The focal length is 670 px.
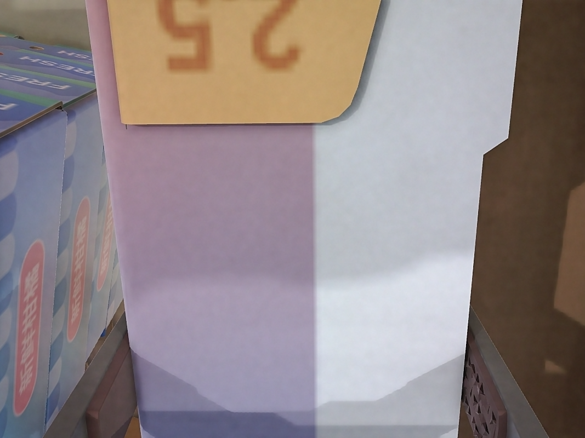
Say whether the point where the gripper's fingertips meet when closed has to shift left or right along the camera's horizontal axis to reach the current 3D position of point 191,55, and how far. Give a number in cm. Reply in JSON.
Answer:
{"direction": "left", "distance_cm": 2.4}

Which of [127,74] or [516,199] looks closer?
[127,74]

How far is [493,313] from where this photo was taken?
10.72 inches

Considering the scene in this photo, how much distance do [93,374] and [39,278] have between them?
0.772 ft

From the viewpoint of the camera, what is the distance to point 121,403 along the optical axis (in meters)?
0.17

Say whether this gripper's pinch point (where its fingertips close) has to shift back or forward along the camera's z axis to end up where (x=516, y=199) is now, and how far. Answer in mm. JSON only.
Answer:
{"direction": "forward", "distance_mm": 47}

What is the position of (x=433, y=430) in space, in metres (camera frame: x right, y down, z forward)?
(0.040, 0.060, 0.188)

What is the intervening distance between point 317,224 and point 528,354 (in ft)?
0.52

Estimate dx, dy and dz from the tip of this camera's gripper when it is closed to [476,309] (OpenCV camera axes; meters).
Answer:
(0.073, 0.002, 0.065)

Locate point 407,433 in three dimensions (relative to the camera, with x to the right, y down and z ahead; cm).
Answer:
(3.2, 6.0, 18.8)

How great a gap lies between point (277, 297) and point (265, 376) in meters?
0.03

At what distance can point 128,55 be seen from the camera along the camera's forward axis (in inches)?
5.80

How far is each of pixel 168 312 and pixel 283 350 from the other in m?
0.03

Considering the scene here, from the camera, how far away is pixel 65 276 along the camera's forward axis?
44.4 cm

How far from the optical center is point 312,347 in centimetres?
17.8

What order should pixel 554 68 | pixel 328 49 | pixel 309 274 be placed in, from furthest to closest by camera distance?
pixel 554 68
pixel 309 274
pixel 328 49

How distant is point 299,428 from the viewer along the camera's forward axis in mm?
188

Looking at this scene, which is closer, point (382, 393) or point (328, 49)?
point (328, 49)

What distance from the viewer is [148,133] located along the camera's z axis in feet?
0.52

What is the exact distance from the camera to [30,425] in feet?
1.39

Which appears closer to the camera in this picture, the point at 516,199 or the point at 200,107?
the point at 200,107

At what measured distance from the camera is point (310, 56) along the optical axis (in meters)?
0.15

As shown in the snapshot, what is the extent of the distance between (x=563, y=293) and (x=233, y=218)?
0.539 ft

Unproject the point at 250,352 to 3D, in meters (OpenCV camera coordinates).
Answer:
(-0.011, 0.036, 0.179)

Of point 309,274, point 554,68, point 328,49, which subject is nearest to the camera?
point 328,49

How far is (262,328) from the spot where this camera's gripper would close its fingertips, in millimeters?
32

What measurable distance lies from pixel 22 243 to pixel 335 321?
8.96 inches
